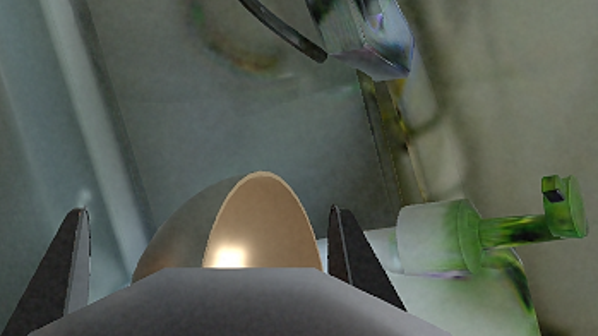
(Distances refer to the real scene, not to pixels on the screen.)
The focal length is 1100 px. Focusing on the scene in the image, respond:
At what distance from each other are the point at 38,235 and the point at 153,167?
0.092m

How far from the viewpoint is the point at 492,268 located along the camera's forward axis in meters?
0.546

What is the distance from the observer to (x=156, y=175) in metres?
0.658

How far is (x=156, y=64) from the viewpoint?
635mm

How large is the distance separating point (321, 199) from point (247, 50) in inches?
3.67

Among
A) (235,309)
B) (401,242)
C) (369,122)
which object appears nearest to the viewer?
(235,309)

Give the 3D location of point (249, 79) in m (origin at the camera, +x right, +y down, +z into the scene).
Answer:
(-0.028, -0.049, 0.617)

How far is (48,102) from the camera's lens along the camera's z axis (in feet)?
1.980

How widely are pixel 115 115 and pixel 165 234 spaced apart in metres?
0.262

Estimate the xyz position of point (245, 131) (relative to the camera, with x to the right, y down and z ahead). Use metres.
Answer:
(-0.030, -0.021, 0.627)

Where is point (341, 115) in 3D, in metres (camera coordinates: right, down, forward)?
(0.023, -0.028, 0.603)

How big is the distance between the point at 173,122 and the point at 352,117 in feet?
0.360

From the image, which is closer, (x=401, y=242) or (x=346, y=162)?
(x=401, y=242)

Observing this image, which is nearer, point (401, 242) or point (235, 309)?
point (235, 309)

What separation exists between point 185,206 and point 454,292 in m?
0.189

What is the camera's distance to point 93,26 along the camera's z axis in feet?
2.103

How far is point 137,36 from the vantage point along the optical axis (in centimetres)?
63.4

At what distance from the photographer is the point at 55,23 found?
24.44 inches

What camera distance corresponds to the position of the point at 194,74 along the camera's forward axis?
2.061 ft

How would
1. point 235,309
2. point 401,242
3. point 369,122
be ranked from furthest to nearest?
point 369,122 > point 401,242 > point 235,309

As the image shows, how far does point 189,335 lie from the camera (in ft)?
0.105

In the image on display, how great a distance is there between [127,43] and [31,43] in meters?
0.062

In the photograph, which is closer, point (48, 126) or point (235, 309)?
point (235, 309)
